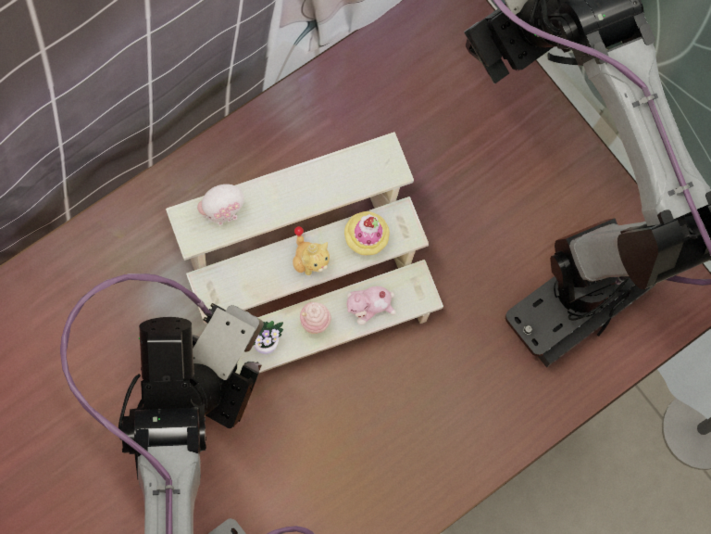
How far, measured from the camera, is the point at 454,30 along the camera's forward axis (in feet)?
7.277

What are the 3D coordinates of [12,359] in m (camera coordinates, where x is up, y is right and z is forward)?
(-0.116, -0.430, 2.057)

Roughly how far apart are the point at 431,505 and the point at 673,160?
0.615 m

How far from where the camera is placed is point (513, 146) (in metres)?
2.177

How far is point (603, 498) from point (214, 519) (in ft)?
3.250

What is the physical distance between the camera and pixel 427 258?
6.981 ft

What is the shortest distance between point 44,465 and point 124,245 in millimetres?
298

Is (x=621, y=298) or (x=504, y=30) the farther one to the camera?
(x=621, y=298)

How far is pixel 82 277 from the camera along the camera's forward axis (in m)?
2.092

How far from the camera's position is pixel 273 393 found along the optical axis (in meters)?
2.066

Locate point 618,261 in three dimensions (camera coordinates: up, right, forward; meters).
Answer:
(0.006, 0.292, 1.820)

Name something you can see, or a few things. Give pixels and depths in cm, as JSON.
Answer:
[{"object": "yellow toy", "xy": [365, 235], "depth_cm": 196.8}, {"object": "tall pink toy", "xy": [317, 315], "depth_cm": 197.8}]

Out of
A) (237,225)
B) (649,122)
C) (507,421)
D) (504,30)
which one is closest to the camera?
(649,122)

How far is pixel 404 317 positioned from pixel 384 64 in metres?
0.365

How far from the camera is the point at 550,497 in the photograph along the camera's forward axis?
2799mm

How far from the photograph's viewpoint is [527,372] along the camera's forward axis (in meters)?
2.095

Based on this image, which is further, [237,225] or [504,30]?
[237,225]

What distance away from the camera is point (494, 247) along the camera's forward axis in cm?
213.7
